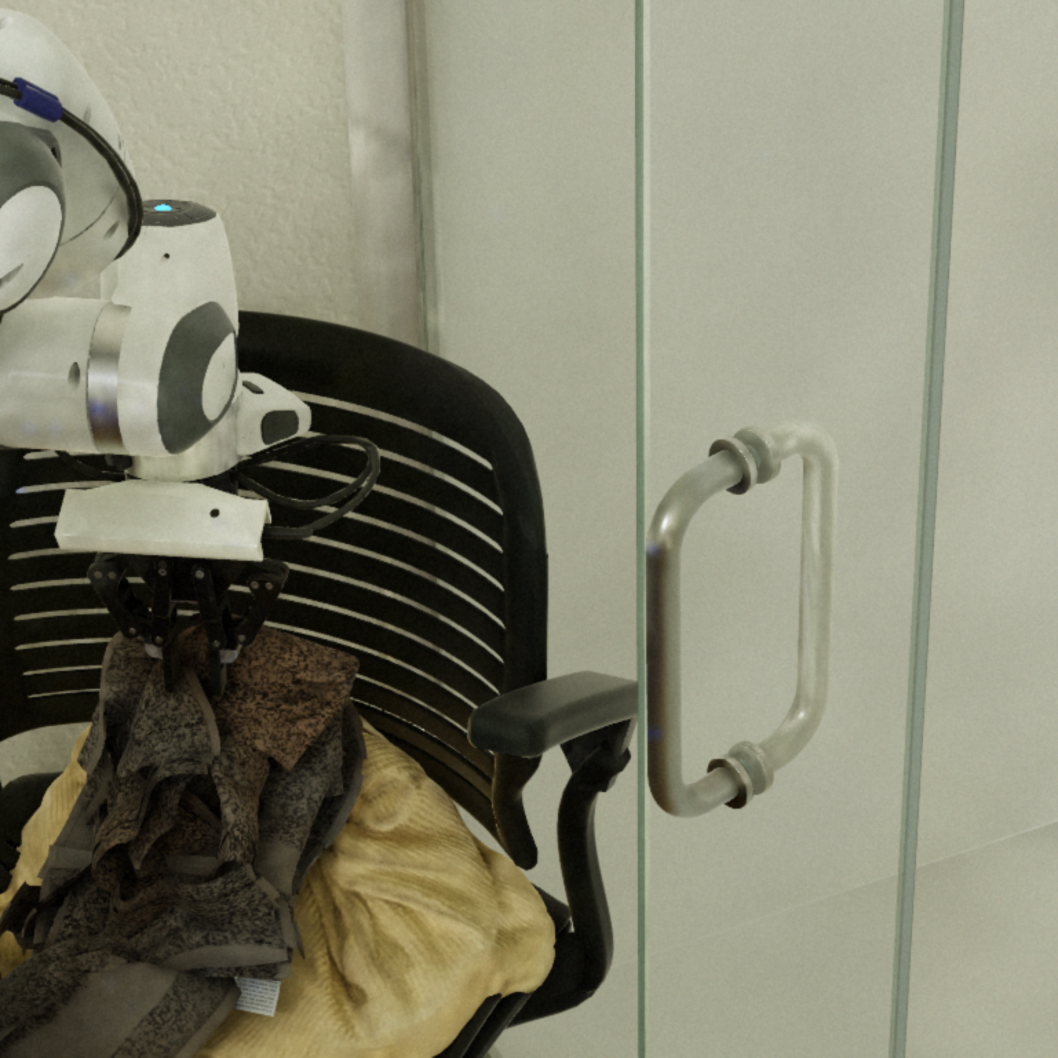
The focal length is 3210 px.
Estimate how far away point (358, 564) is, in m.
2.33
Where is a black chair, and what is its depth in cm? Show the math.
Position in the image: (595, 740)
Endpoints: (326, 321), (583, 1001)
Apparent size = √((583 - 326)² + (1001 - 321)²) = 727 px
Physical size ≈ 53.8 cm
Distance = focal length × physical size / apparent size = 3210 × 53.8 / 727 = 237.5 cm
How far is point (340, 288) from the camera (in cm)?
255.0
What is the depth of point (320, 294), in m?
2.54
